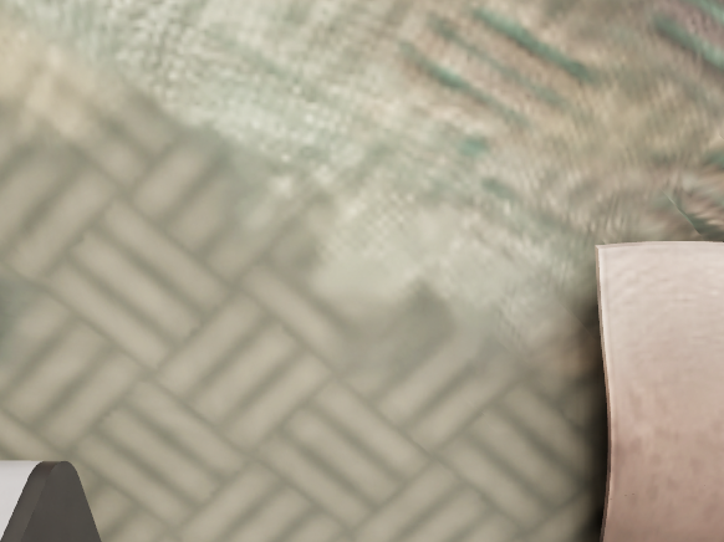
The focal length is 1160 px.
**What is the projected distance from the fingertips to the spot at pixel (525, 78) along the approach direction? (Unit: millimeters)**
46mm

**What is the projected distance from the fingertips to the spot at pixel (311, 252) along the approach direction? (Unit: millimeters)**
41mm

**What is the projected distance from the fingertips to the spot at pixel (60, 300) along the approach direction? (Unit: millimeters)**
39mm

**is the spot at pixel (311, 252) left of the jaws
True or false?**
true

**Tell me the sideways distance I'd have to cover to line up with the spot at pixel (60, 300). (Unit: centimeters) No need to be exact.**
left by 5cm

